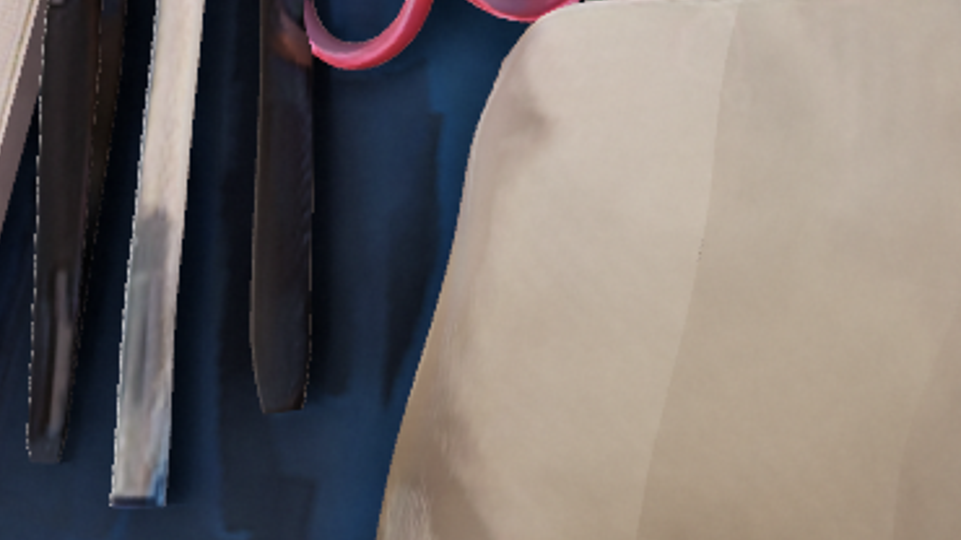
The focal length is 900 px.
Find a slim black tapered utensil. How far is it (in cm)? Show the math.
Location: (76, 14)
Opposite edges: (39, 110), (114, 117)
Size in pixels = √((114 − 39)² + (117 − 110)²) = 75 px
Real size ≈ 1.3 cm
Distance = focal length × real size ÷ size in pixels = 900 × 1.3 ÷ 75 = 15.6 cm
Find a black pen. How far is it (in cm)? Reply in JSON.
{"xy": [281, 180], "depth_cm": 14.8}
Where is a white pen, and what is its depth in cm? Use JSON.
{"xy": [183, 22], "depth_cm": 15.4}
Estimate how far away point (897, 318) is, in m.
0.14
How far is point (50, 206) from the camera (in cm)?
14.7
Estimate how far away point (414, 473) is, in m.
0.14
